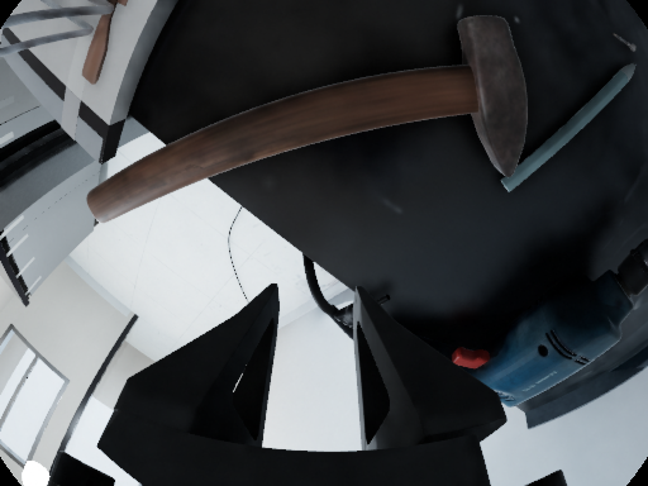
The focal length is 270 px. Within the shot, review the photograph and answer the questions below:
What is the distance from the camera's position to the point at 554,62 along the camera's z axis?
78 millimetres

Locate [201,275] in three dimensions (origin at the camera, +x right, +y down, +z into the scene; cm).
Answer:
(-78.0, 20.6, 158.1)

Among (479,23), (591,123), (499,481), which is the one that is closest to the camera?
(479,23)

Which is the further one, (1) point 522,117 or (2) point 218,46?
(2) point 218,46

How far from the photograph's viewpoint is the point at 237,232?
131.2cm

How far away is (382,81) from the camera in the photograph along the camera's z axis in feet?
0.311

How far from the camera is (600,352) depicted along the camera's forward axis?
0.366 feet

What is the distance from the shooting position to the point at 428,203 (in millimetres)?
143

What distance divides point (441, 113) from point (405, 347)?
9.5cm

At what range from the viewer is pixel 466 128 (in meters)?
0.114

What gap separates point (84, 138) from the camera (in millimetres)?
128

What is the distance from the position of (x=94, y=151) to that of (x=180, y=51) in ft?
0.321

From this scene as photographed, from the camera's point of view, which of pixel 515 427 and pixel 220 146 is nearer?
pixel 220 146

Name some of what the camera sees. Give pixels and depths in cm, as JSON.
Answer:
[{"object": "hammer", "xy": [294, 119], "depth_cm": 10.8}, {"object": "blue-grey pen", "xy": [567, 133], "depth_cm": 9.1}]

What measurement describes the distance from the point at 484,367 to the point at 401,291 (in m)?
0.107

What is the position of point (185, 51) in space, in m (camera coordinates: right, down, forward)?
(-0.077, -0.106, 0.107)

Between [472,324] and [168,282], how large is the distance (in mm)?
1988

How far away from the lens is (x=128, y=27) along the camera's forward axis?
3.26 inches
